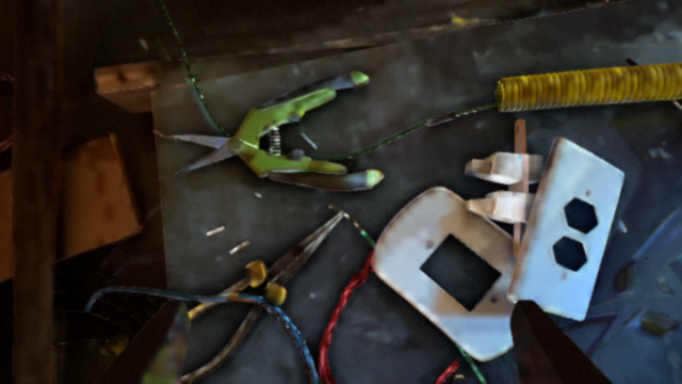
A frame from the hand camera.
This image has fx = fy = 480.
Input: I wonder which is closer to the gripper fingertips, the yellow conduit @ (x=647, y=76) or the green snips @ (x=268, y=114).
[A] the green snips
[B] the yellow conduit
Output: [A]
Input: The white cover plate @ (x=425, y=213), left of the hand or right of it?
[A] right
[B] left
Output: [A]
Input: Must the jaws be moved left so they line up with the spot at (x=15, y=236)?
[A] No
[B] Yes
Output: [B]
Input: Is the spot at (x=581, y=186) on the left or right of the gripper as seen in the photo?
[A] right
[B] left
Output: [A]
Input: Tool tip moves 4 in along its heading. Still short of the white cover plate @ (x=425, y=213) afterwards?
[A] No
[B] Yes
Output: [B]
